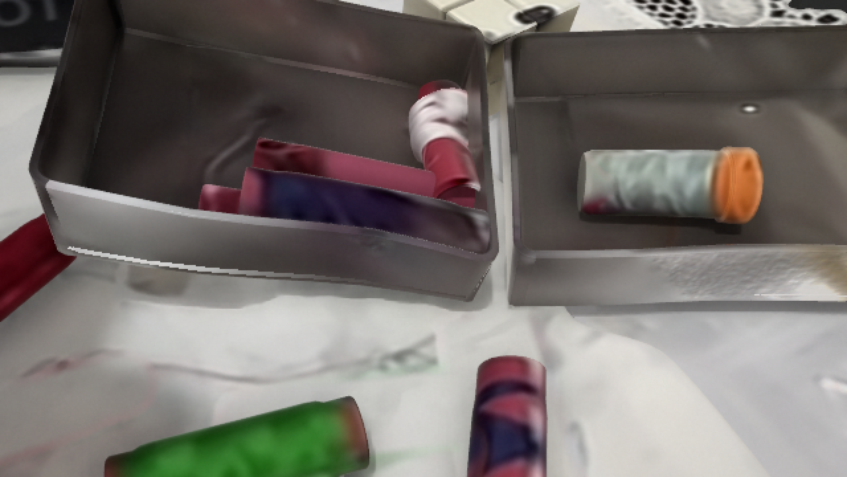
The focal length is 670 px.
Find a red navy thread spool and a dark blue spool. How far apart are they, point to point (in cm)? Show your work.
Red navy thread spool: pixel (522, 415), depth ≈ 13.7 cm
Dark blue spool: pixel (335, 202), depth ≈ 14.0 cm
Gap across the image ≈ 5.8 cm
Depth gap = 14.0 - 13.7 = 0.3 cm
Straight-line distance = √(gap across the image² + depth gap²) = √(5.8² + 0.3²) = 5.8 cm
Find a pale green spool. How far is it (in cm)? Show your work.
Pixel: (725, 172)
Opposite edges: (577, 185), (761, 185)
Span in the image = 761 - 577 = 184 px
Physical span ≈ 4.5 cm
Distance from the camera = focal length · physical span / span in the image = 670 · 4.5 / 184 = 16.4 cm
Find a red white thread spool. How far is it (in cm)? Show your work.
Pixel: (436, 125)
Opposite edges: (410, 143), (468, 134)
Span in the image = √((468 - 410)² + (143 - 134)²) = 59 px
Physical span ≈ 1.6 cm
Distance from the camera = focal length · physical span / span in the image = 670 · 1.6 / 59 = 18.2 cm
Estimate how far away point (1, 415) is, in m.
0.15
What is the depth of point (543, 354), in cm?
16.3
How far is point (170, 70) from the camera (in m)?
0.18
